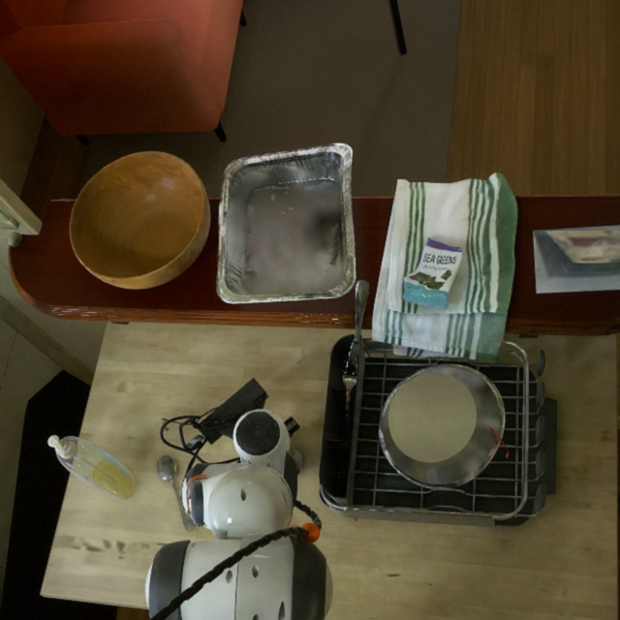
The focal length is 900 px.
Estimate the distance from the camera to the large foil tray seen at (320, 259).
A. 69 cm
B. 173 cm
C. 109 cm
=> B. 173 cm
I need to know: is the large wooden bowl seen at (151, 243) over 78 cm from the camera?
A. No
B. Yes
=> B. Yes
Estimate depth: the point at (427, 609).
A. 463 cm
B. 795 cm
C. 269 cm
D. 157 cm
=> D. 157 cm
depth from camera for the silver spoon seen at (168, 467)
A. 439 cm
B. 178 cm
C. 279 cm
=> B. 178 cm
Compute the norm of the vector from the snack packet seen at (435, 273) to the silver spoon seen at (168, 467).
A. 65 cm
B. 11 cm
C. 20 cm
D. 36 cm
=> A. 65 cm
What distance is the flat rectangular sheet seen at (594, 266) from the camera at?
A. 273 cm
B. 160 cm
C. 468 cm
=> B. 160 cm
